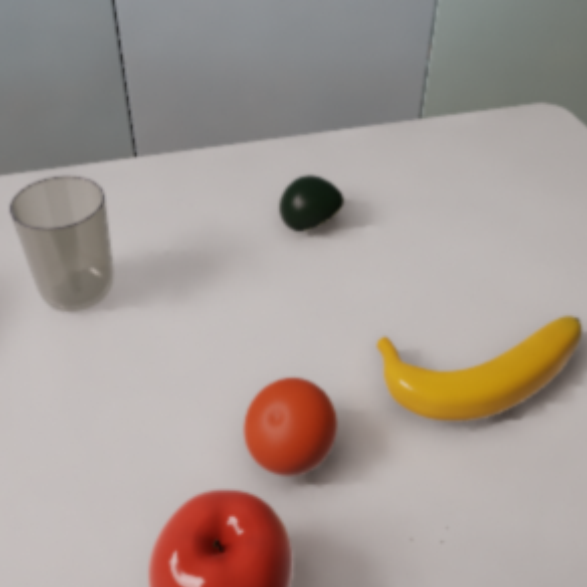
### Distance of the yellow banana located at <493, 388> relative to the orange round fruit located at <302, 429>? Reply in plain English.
Roughly 14.8 cm in a straight line.

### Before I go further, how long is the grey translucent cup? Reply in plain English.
Best guess, 11.0 cm.

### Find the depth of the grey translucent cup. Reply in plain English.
I'd say 55.2 cm.

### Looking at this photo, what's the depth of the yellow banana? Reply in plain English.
That's 53.1 cm.

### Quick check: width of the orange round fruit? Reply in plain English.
I'd estimate 6.3 cm.

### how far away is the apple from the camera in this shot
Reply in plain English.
It's roughly 37.1 cm from the lens.

